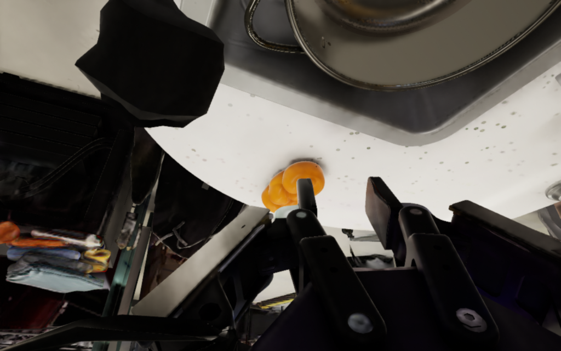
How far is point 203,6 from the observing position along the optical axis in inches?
5.65

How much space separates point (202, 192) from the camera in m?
0.95

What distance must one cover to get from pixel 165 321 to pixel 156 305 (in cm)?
2.0

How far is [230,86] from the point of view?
18.8cm

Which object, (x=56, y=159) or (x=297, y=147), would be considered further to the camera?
(x=56, y=159)

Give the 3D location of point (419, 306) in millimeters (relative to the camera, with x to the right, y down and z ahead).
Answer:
(37, 35, 83)

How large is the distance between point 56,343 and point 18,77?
1.19 m

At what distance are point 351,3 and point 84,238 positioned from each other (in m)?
0.80

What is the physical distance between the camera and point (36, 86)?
3.030ft

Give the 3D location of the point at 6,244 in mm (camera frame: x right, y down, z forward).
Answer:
(-687, 172, 776)

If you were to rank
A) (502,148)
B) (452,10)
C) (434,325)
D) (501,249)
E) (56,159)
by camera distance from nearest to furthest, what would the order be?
1. (434,325)
2. (501,249)
3. (452,10)
4. (502,148)
5. (56,159)

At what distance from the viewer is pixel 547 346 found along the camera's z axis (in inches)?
2.80

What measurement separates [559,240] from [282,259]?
92 millimetres

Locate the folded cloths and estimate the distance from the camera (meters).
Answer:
(57, 252), 0.762 meters

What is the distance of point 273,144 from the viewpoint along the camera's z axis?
0.770 ft

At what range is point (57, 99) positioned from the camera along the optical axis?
962 mm

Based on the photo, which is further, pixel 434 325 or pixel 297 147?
pixel 297 147

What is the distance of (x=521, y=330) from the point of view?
0.247 feet
